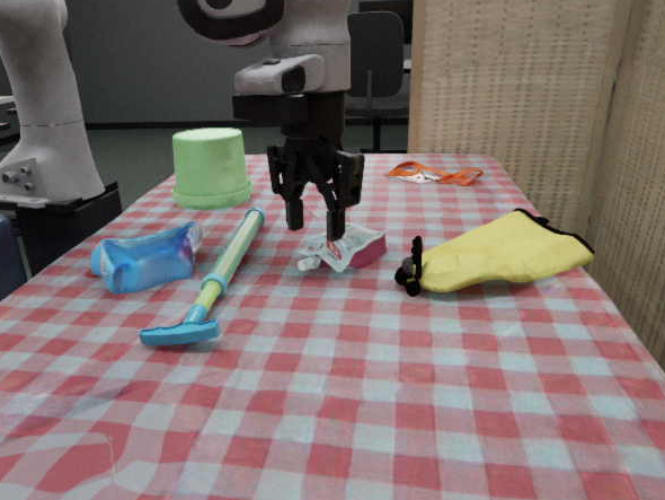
> How far does the green bucket near (210, 156) lie from the point of view of this shot?
The green bucket near (210, 156) sits about 94.1 cm away.
> hey which is further back, the orange neck ribbon near (464, 180) or the blue pack near (140, 256)
It's the orange neck ribbon.
> Could you estimate how far the drink pouch near (352, 251) is from the camera?
Maybe 70.5 cm.
